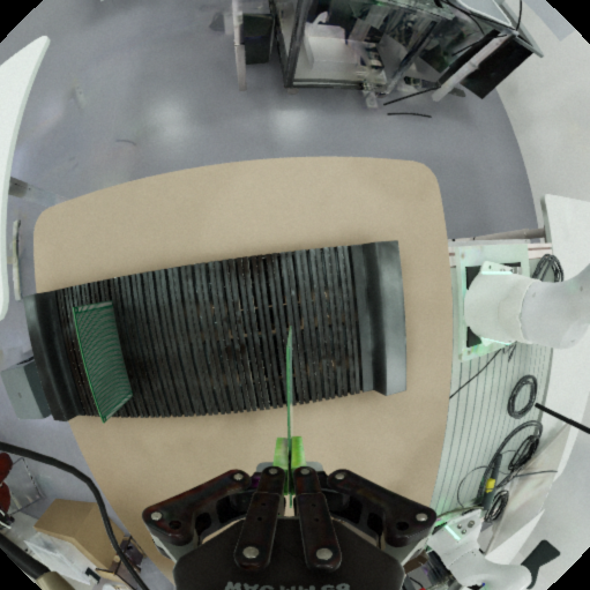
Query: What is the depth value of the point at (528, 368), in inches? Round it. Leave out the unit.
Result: 21
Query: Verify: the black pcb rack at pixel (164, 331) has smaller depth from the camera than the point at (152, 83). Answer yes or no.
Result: yes
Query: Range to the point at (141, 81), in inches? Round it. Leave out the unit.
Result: 42
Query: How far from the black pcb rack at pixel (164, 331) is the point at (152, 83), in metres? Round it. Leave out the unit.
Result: 1.68
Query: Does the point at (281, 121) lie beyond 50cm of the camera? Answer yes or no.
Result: yes
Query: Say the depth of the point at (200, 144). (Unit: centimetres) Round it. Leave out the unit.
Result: 116
